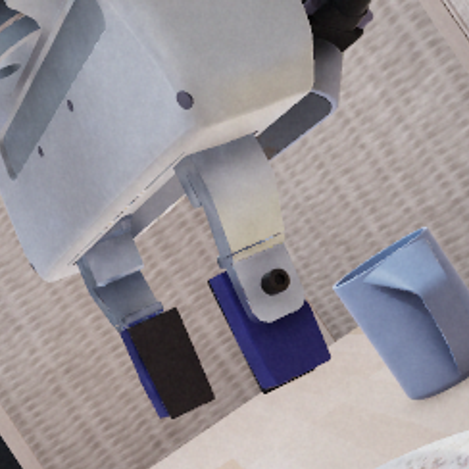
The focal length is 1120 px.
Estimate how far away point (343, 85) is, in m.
1.215
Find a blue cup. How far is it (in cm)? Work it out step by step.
Pixel: (385, 293)
Edge pixels: (375, 347), (466, 285)
Size in the image = √((466 - 375)² + (347 - 285)²) = 110 px
Real size ≈ 7.6 cm
Depth = focal length · real size / size in the image = 1120 · 7.6 / 110 = 77.4 cm
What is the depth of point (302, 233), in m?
1.335
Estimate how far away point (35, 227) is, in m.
0.412
